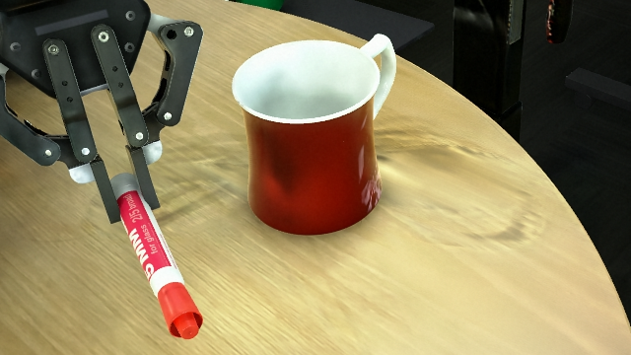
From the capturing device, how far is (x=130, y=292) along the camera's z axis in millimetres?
498

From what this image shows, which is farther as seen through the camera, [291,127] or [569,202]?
[569,202]

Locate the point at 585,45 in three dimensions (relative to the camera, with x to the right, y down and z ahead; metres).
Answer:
(0.695, -0.339, 2.078)

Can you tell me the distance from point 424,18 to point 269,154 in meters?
1.846

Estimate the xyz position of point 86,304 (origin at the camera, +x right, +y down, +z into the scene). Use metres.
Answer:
(-0.140, 0.077, 0.493)

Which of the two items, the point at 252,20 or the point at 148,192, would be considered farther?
the point at 252,20

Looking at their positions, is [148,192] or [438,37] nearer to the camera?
[148,192]

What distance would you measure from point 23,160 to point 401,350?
334 millimetres

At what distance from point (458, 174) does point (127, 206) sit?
0.235 meters

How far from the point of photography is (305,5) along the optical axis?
7.704 feet

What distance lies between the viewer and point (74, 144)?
0.434 metres

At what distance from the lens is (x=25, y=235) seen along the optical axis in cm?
54.6

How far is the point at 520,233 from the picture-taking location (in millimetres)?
514

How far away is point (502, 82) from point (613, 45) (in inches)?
52.30

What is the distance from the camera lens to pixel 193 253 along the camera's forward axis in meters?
0.520

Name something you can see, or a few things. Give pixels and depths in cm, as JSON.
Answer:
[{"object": "red cup", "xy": [329, 85], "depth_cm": 54.6}, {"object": "red marker", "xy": [155, 246], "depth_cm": 42.7}]

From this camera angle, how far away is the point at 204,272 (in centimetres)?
50.6

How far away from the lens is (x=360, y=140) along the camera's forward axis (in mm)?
500
